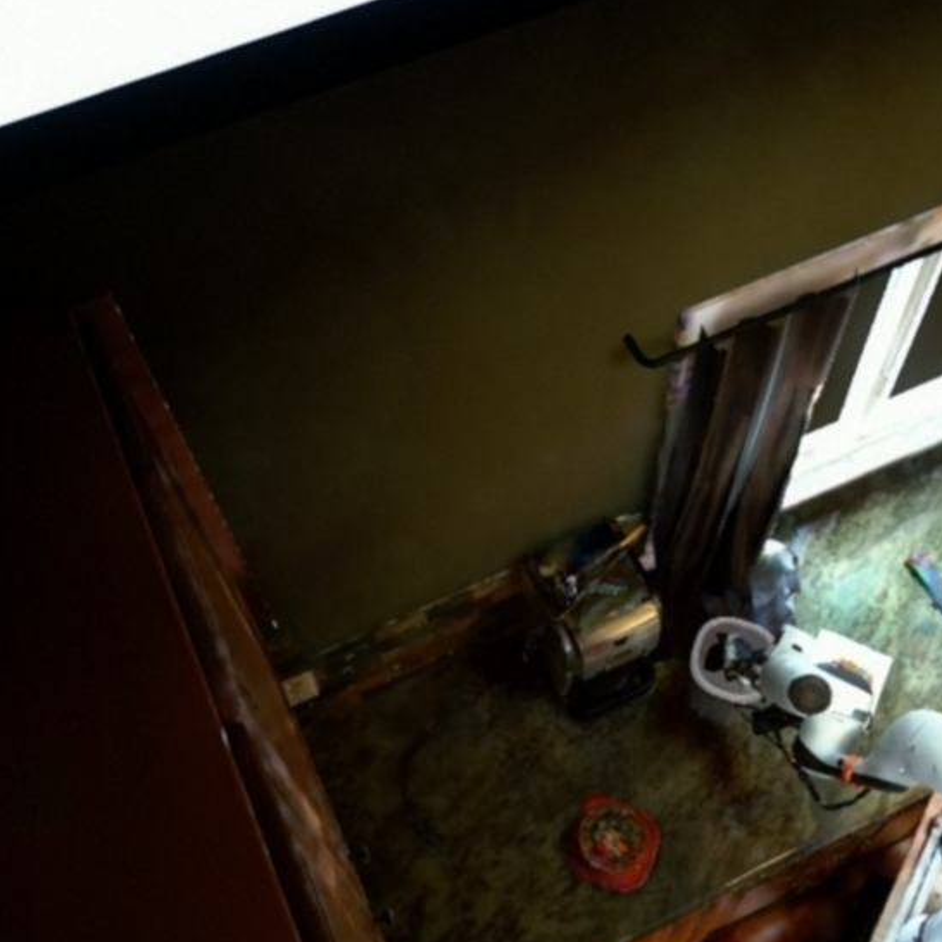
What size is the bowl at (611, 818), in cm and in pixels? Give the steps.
Actual span ≈ 11.9 cm
Edges: (612, 804), (612, 870)
Apparent span = 870 - 804 = 66 px
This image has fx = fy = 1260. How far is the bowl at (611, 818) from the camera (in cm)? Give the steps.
Distance = focal length × actual span / apparent span = 1260 × 11.9 / 66 = 227.2 cm
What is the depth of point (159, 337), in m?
1.405
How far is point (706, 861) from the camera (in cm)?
234.3
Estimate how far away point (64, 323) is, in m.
1.274
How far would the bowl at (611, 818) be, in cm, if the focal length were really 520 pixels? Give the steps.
Distance = focal length × actual span / apparent span = 520 × 11.9 / 66 = 93.8 cm
